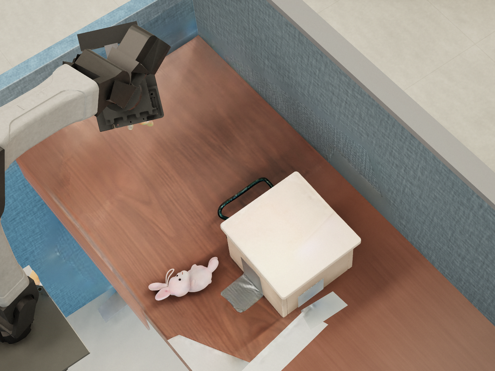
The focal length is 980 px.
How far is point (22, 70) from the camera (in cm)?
163.1
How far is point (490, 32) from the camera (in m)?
2.681
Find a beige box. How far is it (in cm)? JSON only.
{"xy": [292, 251], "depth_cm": 144.4}
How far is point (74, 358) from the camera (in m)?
1.465
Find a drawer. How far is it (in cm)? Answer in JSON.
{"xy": [223, 217], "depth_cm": 155.0}
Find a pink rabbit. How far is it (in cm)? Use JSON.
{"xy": [197, 281], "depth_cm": 151.7}
